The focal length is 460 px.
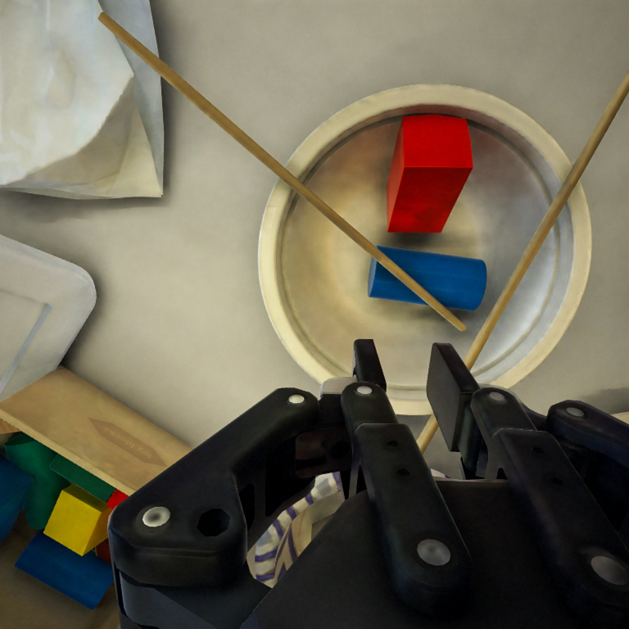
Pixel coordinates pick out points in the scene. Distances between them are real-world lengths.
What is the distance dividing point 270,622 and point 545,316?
20.5 centimetres

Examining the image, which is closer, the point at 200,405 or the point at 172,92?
the point at 172,92

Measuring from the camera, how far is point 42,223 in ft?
0.903

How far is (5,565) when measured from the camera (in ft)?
0.981

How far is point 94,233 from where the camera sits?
0.276 metres

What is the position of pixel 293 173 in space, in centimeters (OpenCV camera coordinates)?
(-0.9, -6.4, 20.8)

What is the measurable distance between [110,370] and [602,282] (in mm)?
310

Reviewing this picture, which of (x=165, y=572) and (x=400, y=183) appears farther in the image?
(x=400, y=183)

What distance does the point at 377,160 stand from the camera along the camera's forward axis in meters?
0.250

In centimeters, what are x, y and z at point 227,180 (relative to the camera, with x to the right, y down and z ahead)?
(-5.1, -7.8, 26.7)

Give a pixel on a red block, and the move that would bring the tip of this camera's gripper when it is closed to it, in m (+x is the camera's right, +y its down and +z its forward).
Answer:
(442, 151), offset (0.024, -0.088, 0.027)

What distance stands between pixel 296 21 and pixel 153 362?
0.215 meters

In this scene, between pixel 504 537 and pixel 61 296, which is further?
pixel 61 296

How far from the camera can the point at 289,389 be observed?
0.400 feet

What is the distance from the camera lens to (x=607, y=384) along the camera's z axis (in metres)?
0.290

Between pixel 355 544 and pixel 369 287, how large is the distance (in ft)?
0.615

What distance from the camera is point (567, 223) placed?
212 millimetres

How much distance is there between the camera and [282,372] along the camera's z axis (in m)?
0.293
